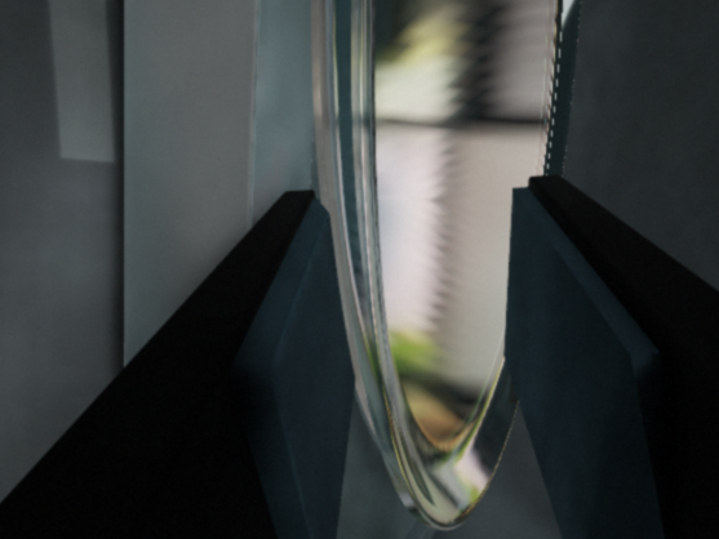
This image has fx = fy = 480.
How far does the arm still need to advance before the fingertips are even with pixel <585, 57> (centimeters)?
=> Approximately 24.5 centimeters
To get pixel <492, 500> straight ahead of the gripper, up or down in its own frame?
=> Down
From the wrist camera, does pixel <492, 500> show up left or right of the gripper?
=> Right
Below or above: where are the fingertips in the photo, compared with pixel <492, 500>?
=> Above
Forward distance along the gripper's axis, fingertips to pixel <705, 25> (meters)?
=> Approximately 0.227 meters
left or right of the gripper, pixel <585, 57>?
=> Right
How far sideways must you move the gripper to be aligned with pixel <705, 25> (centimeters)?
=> Right: 15.8 centimeters
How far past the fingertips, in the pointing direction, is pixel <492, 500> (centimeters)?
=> Approximately 6.8 centimeters
